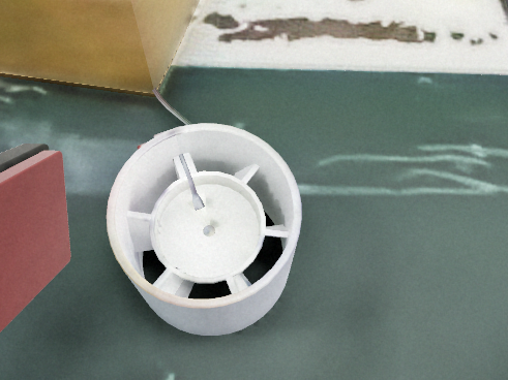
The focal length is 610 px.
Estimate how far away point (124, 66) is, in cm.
23.5
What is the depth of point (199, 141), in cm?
19.3
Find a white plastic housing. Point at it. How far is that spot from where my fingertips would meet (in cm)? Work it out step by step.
Where the fingertips would meet: at (304, 189), depth ≈ 12.3 cm
White plastic housing: at (169, 192), depth ≈ 19.4 cm
Ahead = object depth - fingertip depth = 19.4 - 12.3 = 7.1 cm
Right of the fingertips ≈ -4.0 cm
Down from the fingertips ≈ 0.5 cm
Total distance = √(ahead² + right² + down²) = √(7.1² + (-4.0)² + 0.5²) = 8.2 cm
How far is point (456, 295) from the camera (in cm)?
22.7
